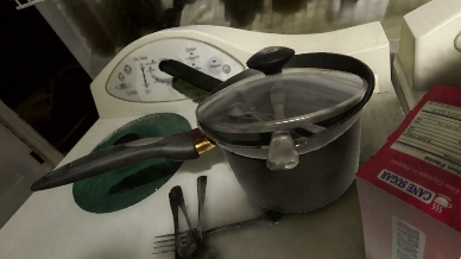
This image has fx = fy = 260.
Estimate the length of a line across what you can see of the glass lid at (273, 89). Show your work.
True span ≈ 15.1 cm
Endpoints: (222, 89), (366, 89)
Span in the image = 366 - 222 = 144 px
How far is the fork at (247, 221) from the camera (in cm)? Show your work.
True span ≈ 9.7 cm
Endpoints: (208, 229), (281, 215)
Span in the image = √((281 - 208)² + (229 - 215)²) = 74 px
Distance from the camera = focal length × true span / span in the image = 260 × 9.7 / 74 = 34.1 cm
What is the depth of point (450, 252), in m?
0.16
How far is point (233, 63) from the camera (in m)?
0.51
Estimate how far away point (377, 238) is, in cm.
22.1
